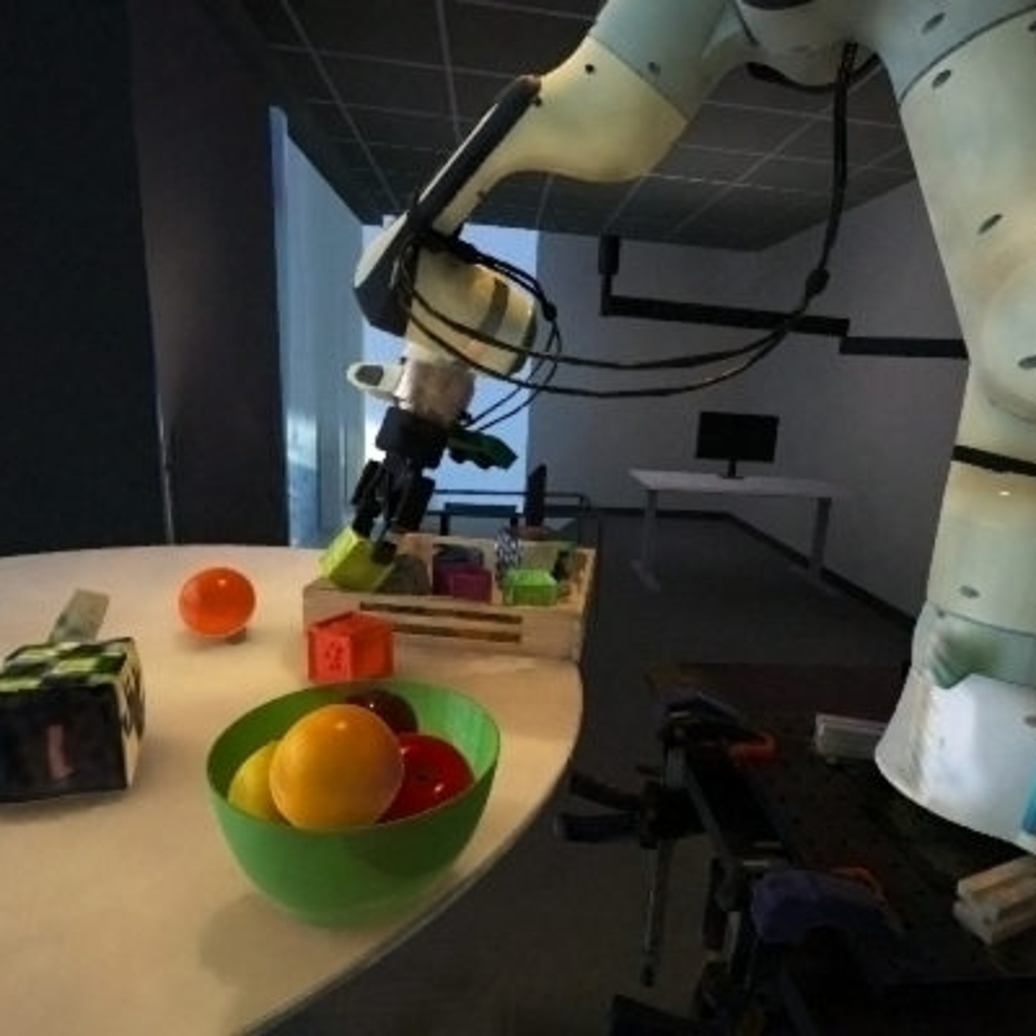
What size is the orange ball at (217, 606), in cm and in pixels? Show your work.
Actual size ≈ 7.0 cm
Edges: (217, 567), (217, 636)
Apparent size = 636 - 567 = 69 px
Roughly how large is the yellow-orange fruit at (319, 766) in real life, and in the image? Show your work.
Actual size ≈ 5.8 cm
Edges: (271, 766), (404, 766)
Apparent size = 404 - 271 = 133 px
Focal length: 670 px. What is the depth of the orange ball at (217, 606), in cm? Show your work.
Distance = focal length × actual size / apparent size = 670 × 7.0 / 69 = 68.0 cm
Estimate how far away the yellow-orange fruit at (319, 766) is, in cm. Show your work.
Distance = focal length × actual size / apparent size = 670 × 5.8 / 133 = 29.2 cm
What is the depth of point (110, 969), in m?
0.32
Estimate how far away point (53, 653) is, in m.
0.46
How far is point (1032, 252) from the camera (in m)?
0.38
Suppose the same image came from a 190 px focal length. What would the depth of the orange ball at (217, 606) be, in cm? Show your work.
Distance = focal length × actual size / apparent size = 190 × 7.0 / 69 = 19.3 cm
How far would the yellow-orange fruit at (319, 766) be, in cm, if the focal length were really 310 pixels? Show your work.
Distance = focal length × actual size / apparent size = 310 × 5.8 / 133 = 13.5 cm
